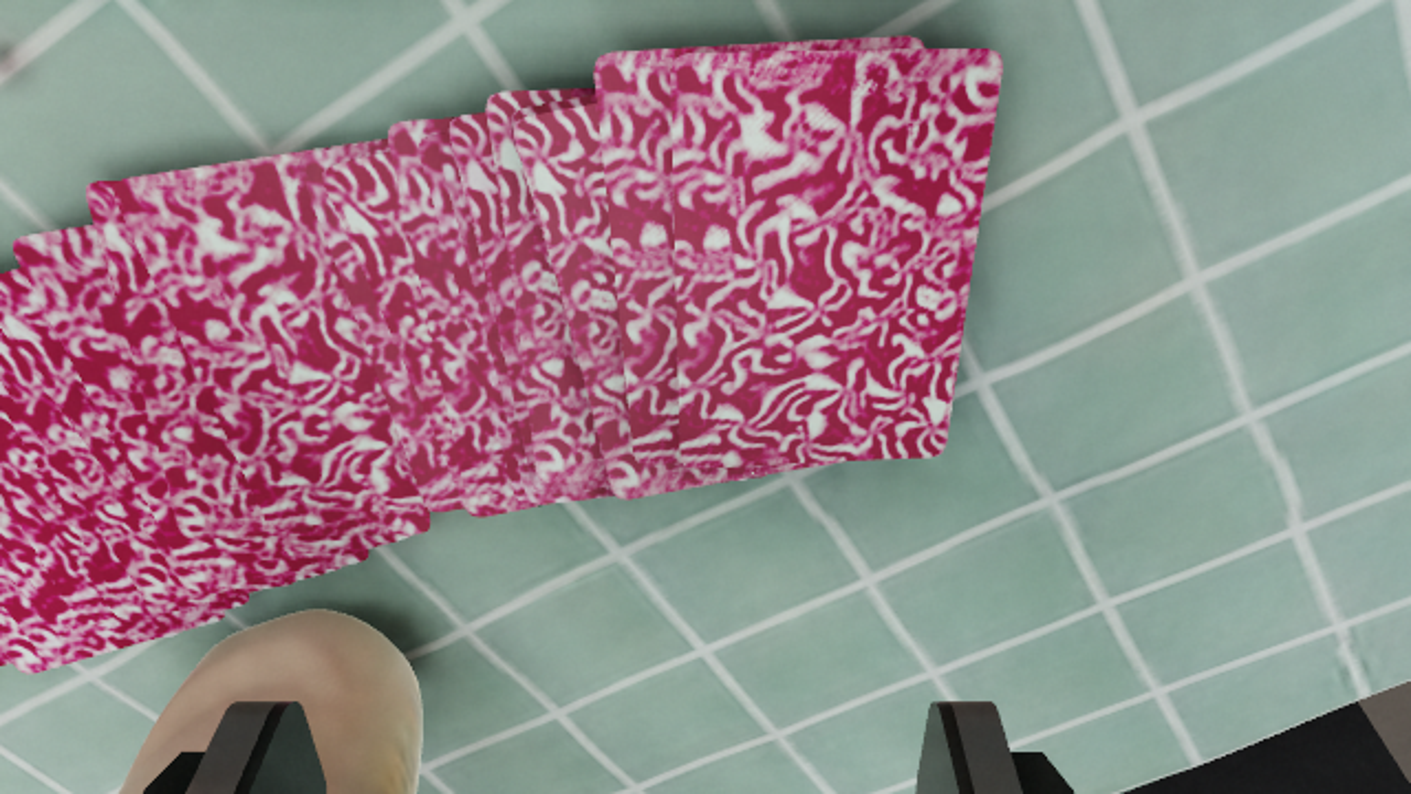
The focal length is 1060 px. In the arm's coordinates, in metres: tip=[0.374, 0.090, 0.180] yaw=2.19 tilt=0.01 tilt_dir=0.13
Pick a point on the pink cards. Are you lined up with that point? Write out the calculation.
Pink cards: pixel (234, 287)
Spot straight below the gripper: (654, 337)
Offset right in the picture ≈ -0.084 m
Offset up in the picture ≈ 0.007 m
Picture right, in the arm's axes = (cos(yaw), sin(yaw)) = (cos(2.19), sin(2.19)) = (-0.580, 0.814)
Picture up, in the arm's axes = (-sin(yaw), cos(yaw)) = (-0.814, -0.580)
Move = offset right × picture right + offset up × picture up = -0.084 × (-0.580, 0.814) + 0.007 × (-0.814, -0.580) = (0.043, -0.072) m
Goal = tip + move = (0.374, 0.090) + (0.043, -0.072) = (0.417, 0.018) m
Length of the move = √(0.043² + (-0.072)²) = 0.084 m
Lined up (within 0.02 m)? 0.084 ≥ 0.02, so no
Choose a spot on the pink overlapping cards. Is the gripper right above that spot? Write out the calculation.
Pink overlapping cards: pixel (464, 428)
Spot straight below the gripper: (654, 337)
Offset right in the picture ≈ -0.043 m
Offset up in the picture ≈ -0.027 m
Picture right, in the arm's axes = (cos(yaw), sin(yaw)) = (cos(2.19), sin(2.19)) = (-0.580, 0.814)
Picture up, in the arm's axes = (-sin(yaw), cos(yaw)) = (-0.814, -0.580)
Move = offset right × picture right + offset up × picture up = -0.043 × (-0.580, 0.814) + (-0.027) × (-0.814, -0.580) = (0.047, -0.019) m
Goal = tip + move = (0.374, 0.090) + (0.047, -0.019) = (0.421, 0.071) m
Length of the move = √(0.047² + (-0.019)²) = 0.051 m
Lined up (within 0.02 m)? 0.051 ≥ 0.02, so no
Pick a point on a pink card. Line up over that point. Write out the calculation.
Pink card: pixel (836, 356)
Spot straight below the gripper: (654, 337)
Offset right in the picture ≈ 0.036 m
Offset up in the picture ≈ -0.005 m
Picture right, in the arm's axes = (cos(yaw), sin(yaw)) = (cos(2.19), sin(2.19)) = (-0.580, 0.814)
Picture up, in the arm's axes = (-sin(yaw), cos(yaw)) = (-0.814, -0.580)
Move = offset right × picture right + offset up × picture up = 0.036 × (-0.580, 0.814) + (-0.005) × (-0.814, -0.580) = (-0.017, 0.032) m
Goal = tip + move = (0.374, 0.090) + (-0.017, 0.032) = (0.357, 0.122) m
Length of the move = √((-0.017)² + 0.032²) = 0.036 m
Already lined up (within 0.02 m)? 0.036 ≥ 0.02, so no
